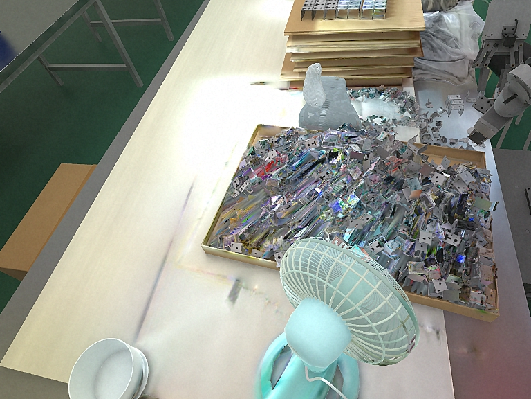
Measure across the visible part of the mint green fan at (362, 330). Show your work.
True size ≈ 17.6 cm
Edge pixels: (289, 317), (418, 341)
Size in the image = sqrt((418 - 289)^2 + (341 - 317)^2) = 131 px
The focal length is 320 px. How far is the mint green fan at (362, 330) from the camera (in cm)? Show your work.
Distance = focal length * true size / size in the image = 320 * 17.6 / 131 = 43.0 cm
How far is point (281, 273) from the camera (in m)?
0.492
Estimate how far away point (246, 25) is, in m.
1.434
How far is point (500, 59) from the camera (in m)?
1.584
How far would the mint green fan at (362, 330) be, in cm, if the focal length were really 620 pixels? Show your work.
Distance = focal length * true size / size in the image = 620 * 17.6 / 131 = 83.3 cm
